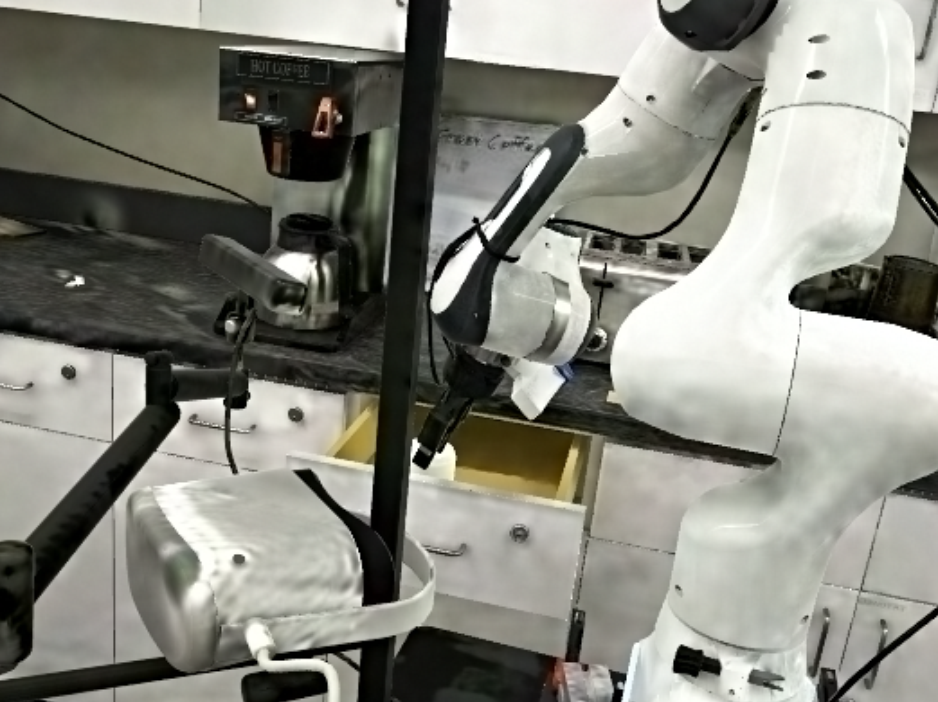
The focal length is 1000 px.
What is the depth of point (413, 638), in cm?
107.8
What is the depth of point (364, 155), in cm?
169.6
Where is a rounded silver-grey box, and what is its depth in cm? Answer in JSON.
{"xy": [315, 551], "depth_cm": 68.9}
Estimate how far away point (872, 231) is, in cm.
70.8
